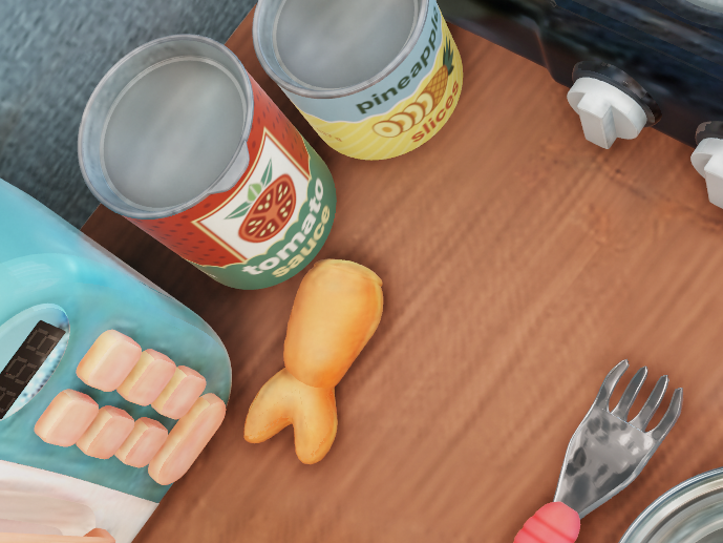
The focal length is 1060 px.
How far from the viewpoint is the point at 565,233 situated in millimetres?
385

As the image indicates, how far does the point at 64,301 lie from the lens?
11.29 inches

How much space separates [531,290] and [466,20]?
4.35 inches

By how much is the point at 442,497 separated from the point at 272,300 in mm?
103

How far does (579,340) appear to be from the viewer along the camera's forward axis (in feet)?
1.218

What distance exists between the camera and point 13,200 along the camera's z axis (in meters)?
0.324

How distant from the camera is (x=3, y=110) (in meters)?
0.397

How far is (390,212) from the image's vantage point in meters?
0.410

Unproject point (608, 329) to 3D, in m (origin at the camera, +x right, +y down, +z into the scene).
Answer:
(0.085, 0.020, 0.369)

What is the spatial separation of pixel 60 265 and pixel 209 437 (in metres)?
0.116

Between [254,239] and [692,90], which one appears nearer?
[692,90]

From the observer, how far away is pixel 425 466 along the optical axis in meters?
0.374

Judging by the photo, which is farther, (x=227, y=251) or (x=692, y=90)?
(x=227, y=251)

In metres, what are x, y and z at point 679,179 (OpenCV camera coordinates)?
(0.112, -0.032, 0.378)

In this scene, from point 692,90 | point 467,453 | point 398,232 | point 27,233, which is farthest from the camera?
point 398,232

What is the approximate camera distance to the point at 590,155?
39.1 cm

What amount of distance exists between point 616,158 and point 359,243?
100mm

